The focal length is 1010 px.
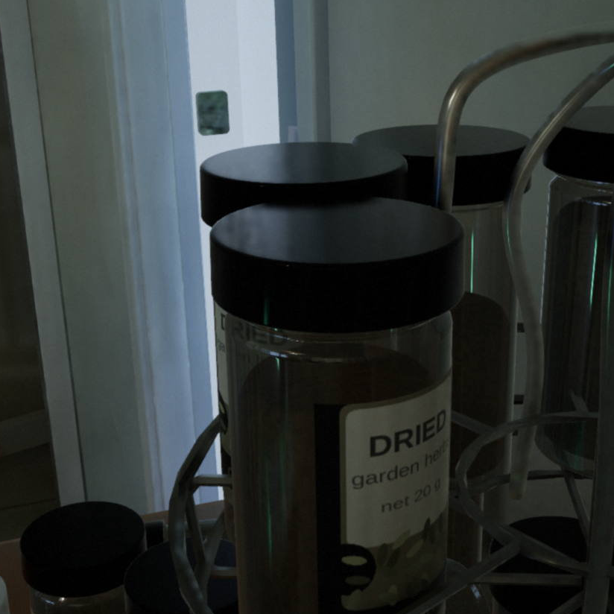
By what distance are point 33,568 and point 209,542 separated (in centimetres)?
13.4

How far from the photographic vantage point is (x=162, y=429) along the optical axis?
1.49m

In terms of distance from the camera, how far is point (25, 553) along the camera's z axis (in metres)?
0.34

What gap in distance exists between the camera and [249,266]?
0.15 metres

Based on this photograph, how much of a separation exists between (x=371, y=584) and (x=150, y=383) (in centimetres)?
131.7

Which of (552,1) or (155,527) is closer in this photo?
(552,1)

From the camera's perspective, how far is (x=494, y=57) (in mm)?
182

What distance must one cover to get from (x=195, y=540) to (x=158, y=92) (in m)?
1.17

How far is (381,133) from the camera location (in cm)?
24.9

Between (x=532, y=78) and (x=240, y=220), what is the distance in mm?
220

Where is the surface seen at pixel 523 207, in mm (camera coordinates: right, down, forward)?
(82, -38, 381)

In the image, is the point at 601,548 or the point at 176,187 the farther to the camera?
the point at 176,187

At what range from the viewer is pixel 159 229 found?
138.6 centimetres

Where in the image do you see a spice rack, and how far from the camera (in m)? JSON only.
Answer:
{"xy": [609, 551], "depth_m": 0.178}

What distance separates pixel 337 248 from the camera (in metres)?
0.16

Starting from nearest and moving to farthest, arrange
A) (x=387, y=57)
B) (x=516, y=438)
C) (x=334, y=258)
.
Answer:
(x=334, y=258) → (x=516, y=438) → (x=387, y=57)

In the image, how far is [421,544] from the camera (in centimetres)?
17.4

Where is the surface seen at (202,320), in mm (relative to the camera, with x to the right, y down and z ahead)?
(-150, 20, 1441)
